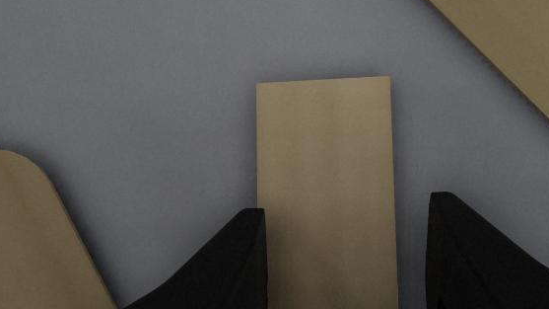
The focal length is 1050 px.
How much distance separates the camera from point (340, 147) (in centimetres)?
14.6

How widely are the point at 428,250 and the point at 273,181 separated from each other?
25mm

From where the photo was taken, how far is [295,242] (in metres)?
0.14

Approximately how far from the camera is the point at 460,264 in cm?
10.6

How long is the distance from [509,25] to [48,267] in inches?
2.84

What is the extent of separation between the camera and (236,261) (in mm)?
112

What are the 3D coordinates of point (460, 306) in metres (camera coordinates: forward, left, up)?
(0.106, -0.019, -0.016)

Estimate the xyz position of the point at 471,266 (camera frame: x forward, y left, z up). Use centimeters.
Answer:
(10.0, -1.9, -1.1)

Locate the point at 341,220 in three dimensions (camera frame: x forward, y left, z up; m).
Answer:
(0.144, -0.009, -0.009)

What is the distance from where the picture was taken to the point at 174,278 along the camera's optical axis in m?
0.11

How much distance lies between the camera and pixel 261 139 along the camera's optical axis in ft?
0.49

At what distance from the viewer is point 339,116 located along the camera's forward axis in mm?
147

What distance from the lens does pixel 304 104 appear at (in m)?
0.15

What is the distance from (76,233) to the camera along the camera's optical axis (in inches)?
5.77
